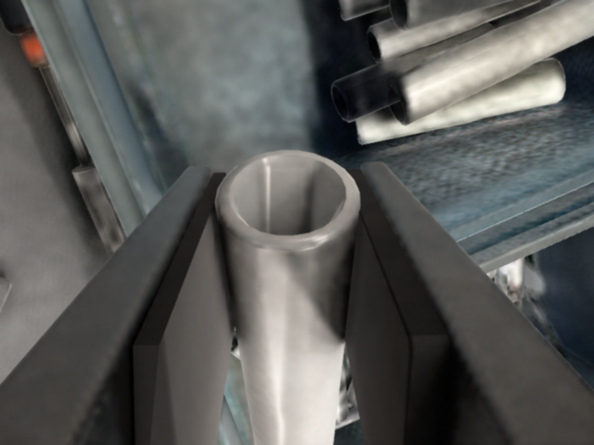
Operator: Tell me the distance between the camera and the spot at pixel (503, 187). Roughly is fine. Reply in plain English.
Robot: 17 centimeters, roughly.
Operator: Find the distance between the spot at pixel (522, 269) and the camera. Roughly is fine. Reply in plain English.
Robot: I'd say 27 centimeters.
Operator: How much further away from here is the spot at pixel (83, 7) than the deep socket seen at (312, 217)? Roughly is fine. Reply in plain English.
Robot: Around 10 centimeters, I think.
